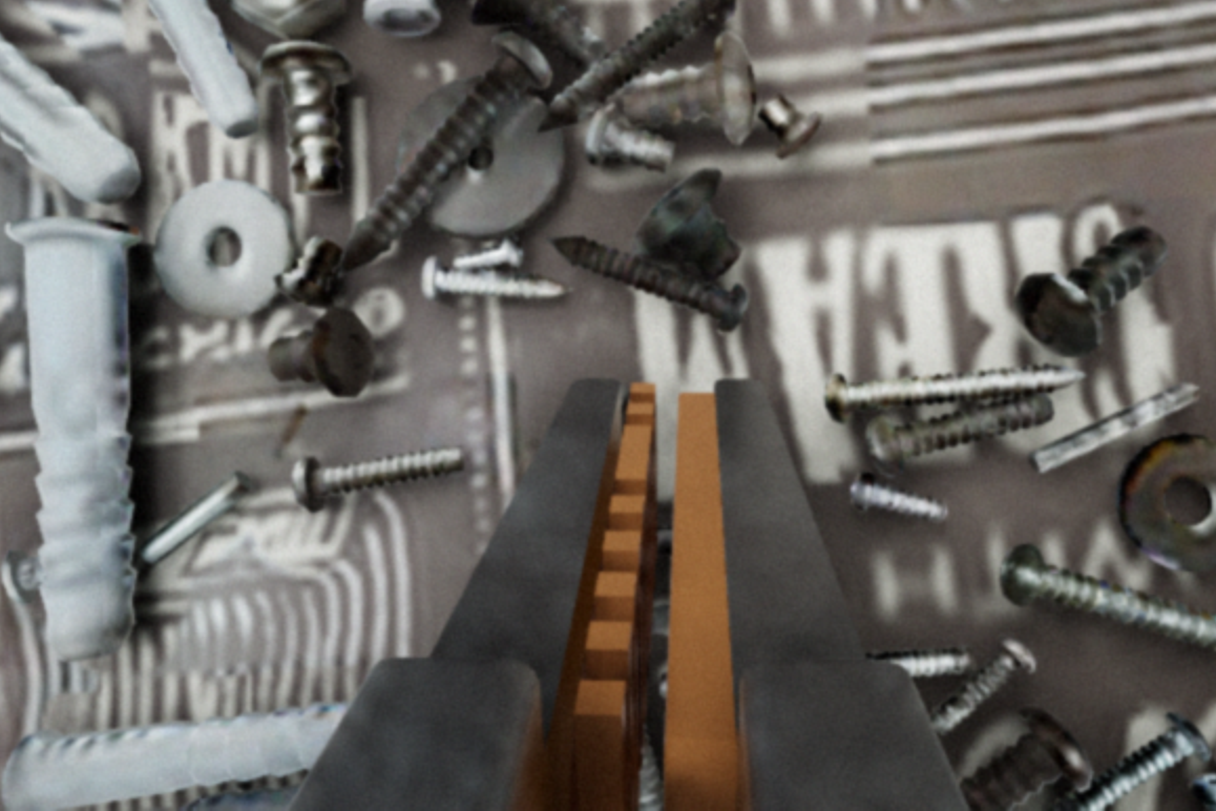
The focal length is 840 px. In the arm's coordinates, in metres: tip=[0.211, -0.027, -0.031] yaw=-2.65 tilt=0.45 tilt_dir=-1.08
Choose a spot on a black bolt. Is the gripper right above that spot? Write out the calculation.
Black bolt: at (1076, 333)
Where the gripper would land: (669, 460)
Gap right in the picture ≈ 0.036 m
Gap up in the picture ≈ 0.012 m
Picture right, in the arm's axes = (cos(yaw), sin(yaw)) = (cos(-2.65), sin(-2.65)) = (-0.882, -0.472)
Picture up, in the arm's axes = (-sin(yaw), cos(yaw)) = (0.472, -0.882)
Move = gap right × picture right + gap up × picture up = 0.036 × (-0.882, -0.472) + 0.012 × (0.472, -0.882) = (-0.026, -0.028) m
Goal = tip + move = (0.211, -0.027) + (-0.026, -0.028) = (0.185, -0.055) m
Length of the move = √((-0.026)² + (-0.028)²) = 0.038 m
Lined up (within 0.02 m)? 0.038 ≥ 0.02, so no
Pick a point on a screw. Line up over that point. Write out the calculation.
Screw: at (1015, 385)
Where the gripper would land: (669, 460)
Gap right in the picture ≈ 0.032 m
Gap up in the picture ≈ 0.008 m
Picture right, in the arm's axes = (cos(yaw), sin(yaw)) = (cos(-2.65), sin(-2.65)) = (-0.882, -0.472)
Picture up, in the arm's axes = (-sin(yaw), cos(yaw)) = (0.472, -0.882)
Move = gap right × picture right + gap up × picture up = 0.032 × (-0.882, -0.472) + 0.008 × (0.472, -0.882) = (-0.024, -0.022) m
Goal = tip + move = (0.211, -0.027) + (-0.024, -0.022) = (0.187, -0.049) m
Length of the move = √((-0.024)² + (-0.022)²) = 0.033 m
Lined up to begin with (within 0.02 m)? 0.033 ≥ 0.02, so no
